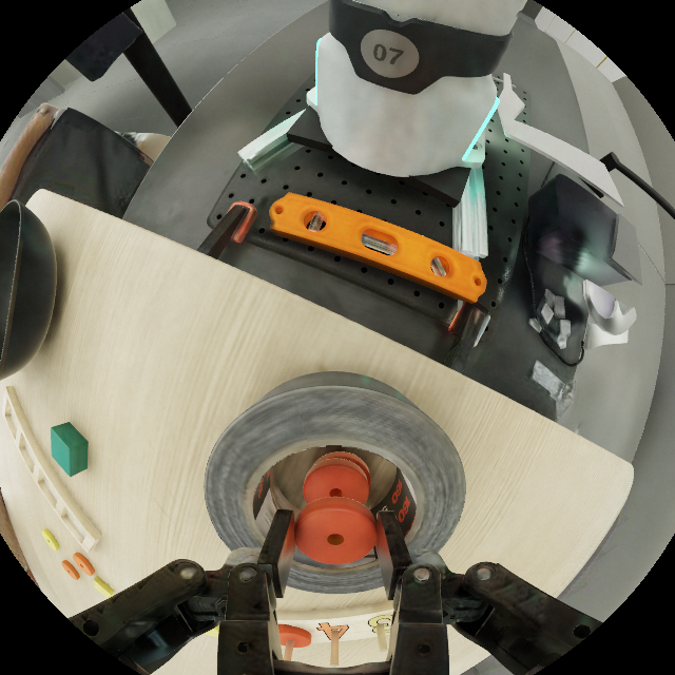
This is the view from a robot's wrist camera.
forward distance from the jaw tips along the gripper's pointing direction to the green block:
3 cm
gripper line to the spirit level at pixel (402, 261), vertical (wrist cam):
up by 15 cm
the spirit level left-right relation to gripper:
right
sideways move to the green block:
left by 22 cm
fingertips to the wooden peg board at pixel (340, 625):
right by 0 cm, down by 17 cm, forward by 4 cm
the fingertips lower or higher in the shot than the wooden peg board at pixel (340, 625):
higher
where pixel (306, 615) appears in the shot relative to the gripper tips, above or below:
below
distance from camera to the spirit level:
21 cm
